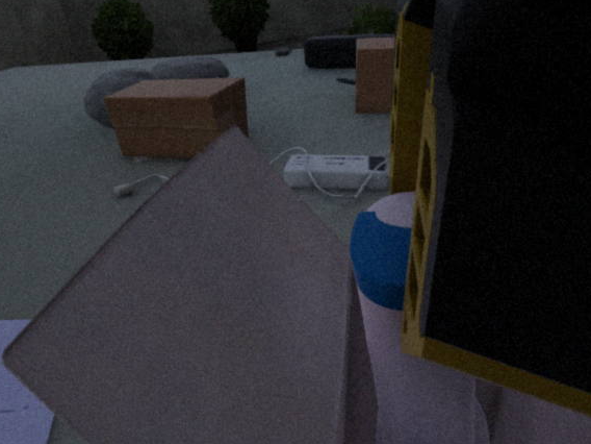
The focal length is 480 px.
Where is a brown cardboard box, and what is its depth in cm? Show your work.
Location: (175, 108)
Edge pixels: (111, 121), (247, 117)
Apparent size = sqrt((247 - 111)^2 + (121 - 117)^2) = 136 px
True size ≈ 24.8 cm
Distance = focal length * true size / apparent size = 480 * 24.8 / 136 = 87.5 cm
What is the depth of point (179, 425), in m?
0.086
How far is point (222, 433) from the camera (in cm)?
9.2
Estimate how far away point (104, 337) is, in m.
0.086
